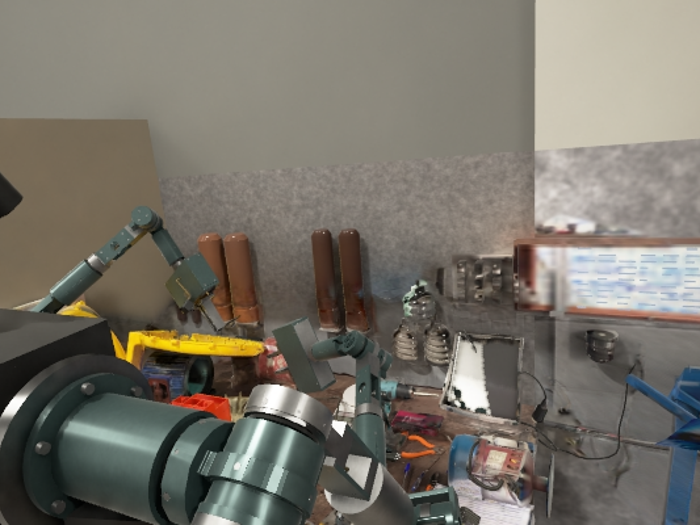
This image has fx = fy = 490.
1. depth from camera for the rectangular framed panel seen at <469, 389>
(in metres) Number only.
1.33
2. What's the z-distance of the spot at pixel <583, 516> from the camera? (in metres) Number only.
1.38
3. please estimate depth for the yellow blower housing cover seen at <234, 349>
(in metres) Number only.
1.39
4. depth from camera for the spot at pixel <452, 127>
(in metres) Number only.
1.29
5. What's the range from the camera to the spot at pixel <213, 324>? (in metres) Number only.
1.12
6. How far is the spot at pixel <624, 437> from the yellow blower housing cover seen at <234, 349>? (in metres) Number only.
1.06
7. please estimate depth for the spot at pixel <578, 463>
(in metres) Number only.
1.35
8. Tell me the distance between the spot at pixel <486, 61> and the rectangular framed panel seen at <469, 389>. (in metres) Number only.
0.85
